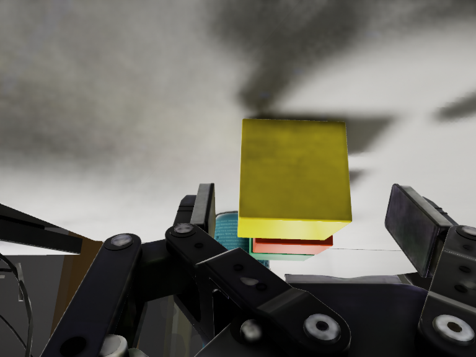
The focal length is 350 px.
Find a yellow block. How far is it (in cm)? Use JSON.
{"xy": [316, 199], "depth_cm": 15.6}
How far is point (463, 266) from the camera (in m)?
0.090
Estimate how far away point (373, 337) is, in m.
0.075
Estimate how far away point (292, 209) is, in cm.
15.5
